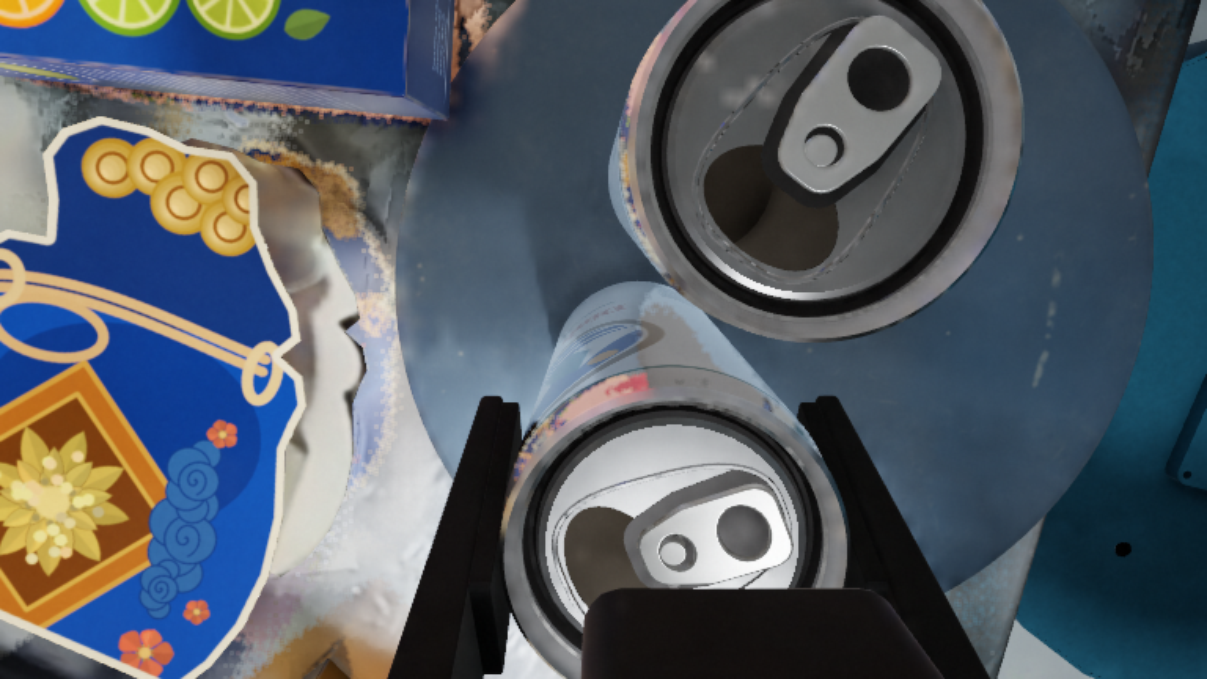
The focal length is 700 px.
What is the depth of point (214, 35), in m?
0.169
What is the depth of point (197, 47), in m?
0.170
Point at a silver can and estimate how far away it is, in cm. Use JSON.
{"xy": [909, 109], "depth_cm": 9.0}
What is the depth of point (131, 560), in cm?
18.7
